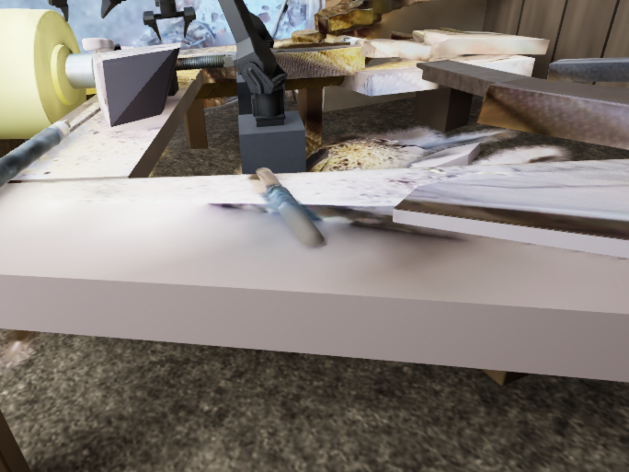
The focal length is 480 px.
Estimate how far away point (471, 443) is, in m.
0.749
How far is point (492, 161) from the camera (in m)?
1.676
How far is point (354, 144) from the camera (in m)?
1.921
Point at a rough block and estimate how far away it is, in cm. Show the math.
Position in the image: (145, 74)
Opposite edges: (96, 90), (170, 81)
Size in the image = √((170 - 96)² + (90 - 81)²) = 75 px
True size ≈ 17.5 cm
Depth = focal length × true size / size in the image = 480 × 17.5 / 75 = 112.0 cm
